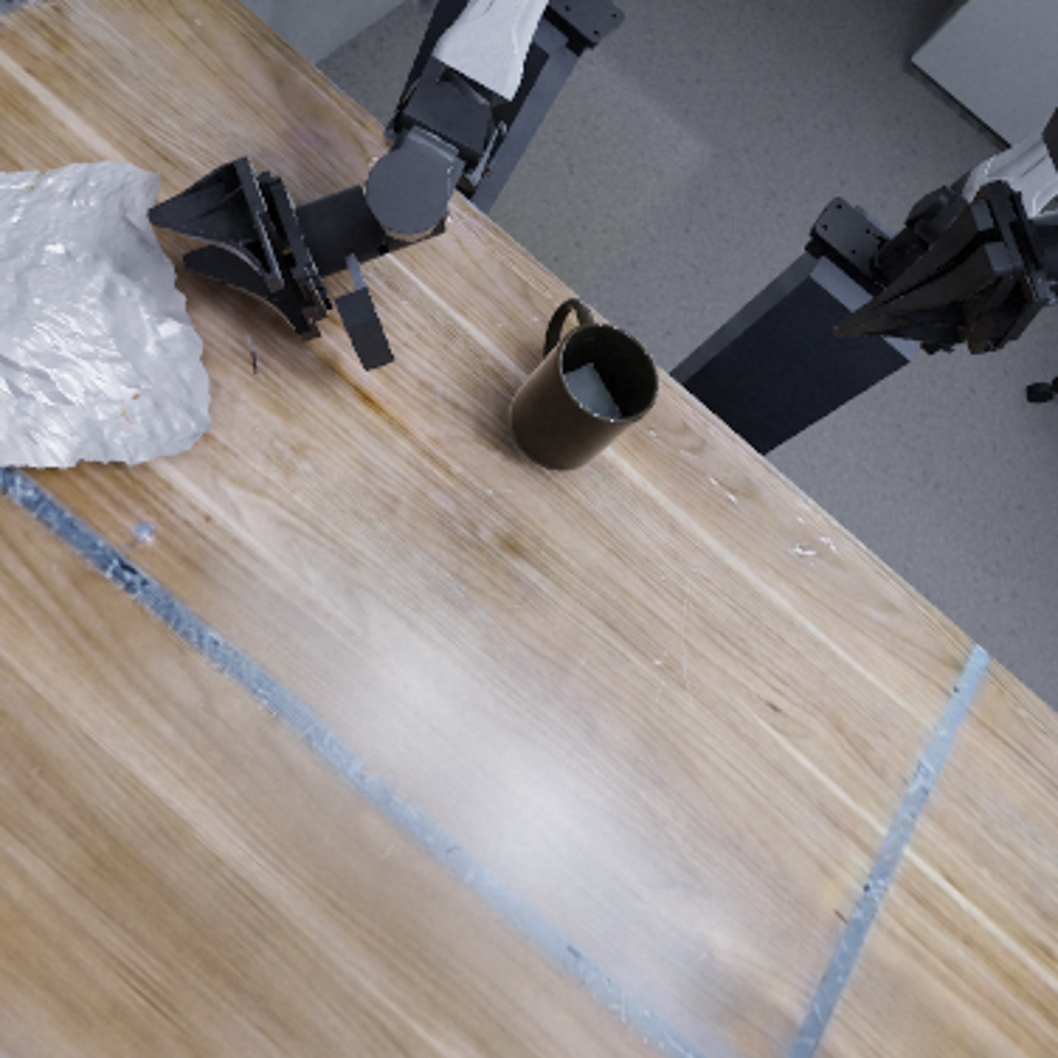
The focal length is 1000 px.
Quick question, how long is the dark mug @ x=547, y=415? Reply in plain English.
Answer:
At its longest, the dark mug @ x=547, y=415 measures roughly 13.4 cm.
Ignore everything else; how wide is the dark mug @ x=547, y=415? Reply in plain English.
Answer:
To grasp the dark mug @ x=547, y=415, the gripper must open about 8.9 cm.
